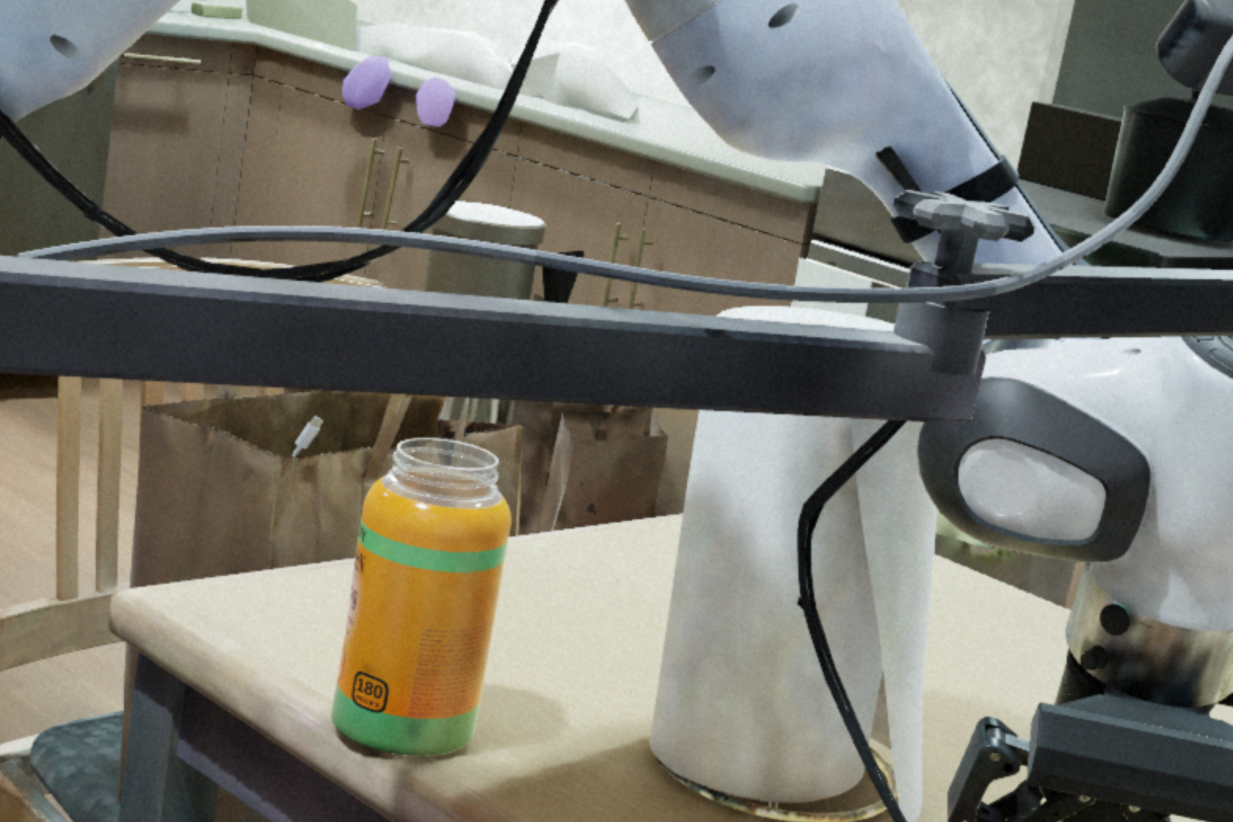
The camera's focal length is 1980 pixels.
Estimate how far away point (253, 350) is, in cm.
49.0
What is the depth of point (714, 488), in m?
1.173
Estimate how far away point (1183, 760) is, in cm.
92.0
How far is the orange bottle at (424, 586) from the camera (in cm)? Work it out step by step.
True size ≈ 19.1 cm
Opposite edges: (397, 754), (449, 441)
Apparent size = sqrt((449 - 397)^2 + (754 - 441)^2) = 317 px
Distance from the camera = focal length * true size / apparent size = 1980 * 19.1 / 317 = 119.3 cm
